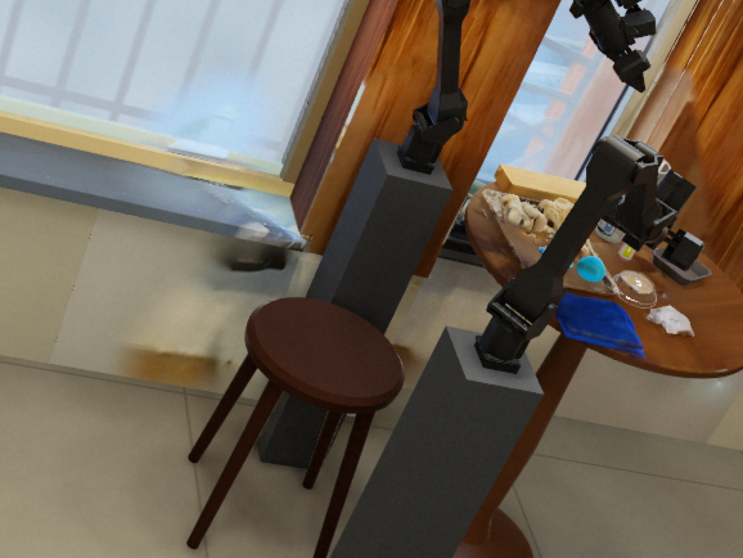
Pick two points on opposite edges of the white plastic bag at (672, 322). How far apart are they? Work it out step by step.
Real size ≈ 8.7 cm
Opposite edges: (653, 308), (692, 336)
Apparent size = √((692 − 653)² + (336 − 308)²) = 48 px
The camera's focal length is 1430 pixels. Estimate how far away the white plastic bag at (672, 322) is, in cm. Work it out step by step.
Depth = focal length × real size / apparent size = 1430 × 8.7 / 48 = 259.2 cm
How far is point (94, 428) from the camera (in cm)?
301.7
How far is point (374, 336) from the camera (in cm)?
283.2
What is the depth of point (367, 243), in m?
2.828
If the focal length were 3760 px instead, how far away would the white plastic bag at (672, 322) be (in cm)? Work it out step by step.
Depth = focal length × real size / apparent size = 3760 × 8.7 / 48 = 681.5 cm
